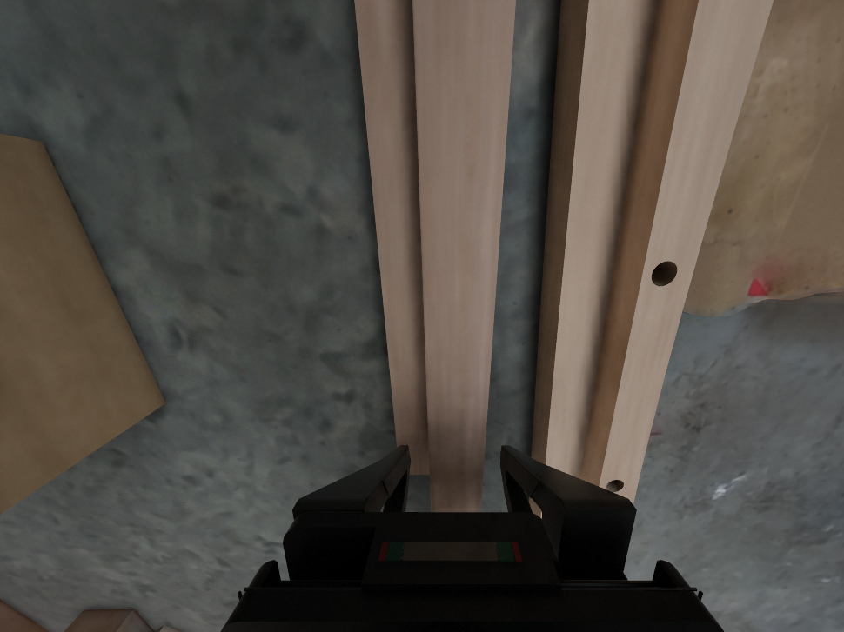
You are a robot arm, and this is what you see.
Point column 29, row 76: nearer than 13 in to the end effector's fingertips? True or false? true
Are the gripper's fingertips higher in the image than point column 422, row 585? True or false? true
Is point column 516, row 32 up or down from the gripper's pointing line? up
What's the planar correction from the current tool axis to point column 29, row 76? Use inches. 7.0 in to the left, 6.9 in up
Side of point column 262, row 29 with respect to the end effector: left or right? left
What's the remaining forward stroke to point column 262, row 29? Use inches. 0.3 in
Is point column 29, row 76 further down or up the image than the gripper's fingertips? up
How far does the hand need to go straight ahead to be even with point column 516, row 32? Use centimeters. 0.7 cm
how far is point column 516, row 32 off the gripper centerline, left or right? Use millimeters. 23 mm to the right
